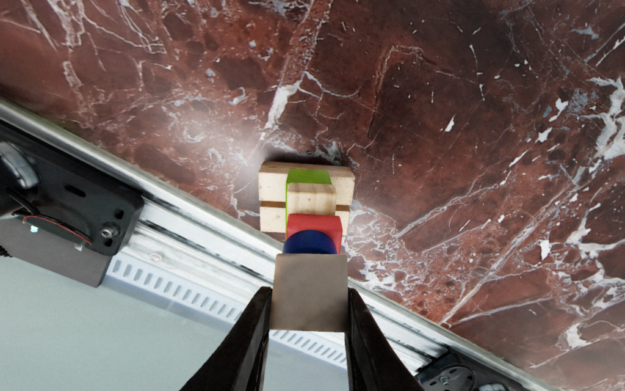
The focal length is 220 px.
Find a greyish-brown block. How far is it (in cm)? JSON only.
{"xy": [321, 300], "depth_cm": 8.4}
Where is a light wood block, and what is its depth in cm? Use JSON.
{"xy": [324, 196], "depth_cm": 12.4}
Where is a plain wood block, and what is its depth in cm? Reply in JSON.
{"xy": [296, 165], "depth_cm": 18.6}
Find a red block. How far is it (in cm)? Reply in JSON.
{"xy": [323, 221], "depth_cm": 12.2}
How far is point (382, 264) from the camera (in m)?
0.24
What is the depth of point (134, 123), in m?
0.18
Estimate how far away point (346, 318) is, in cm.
8.2
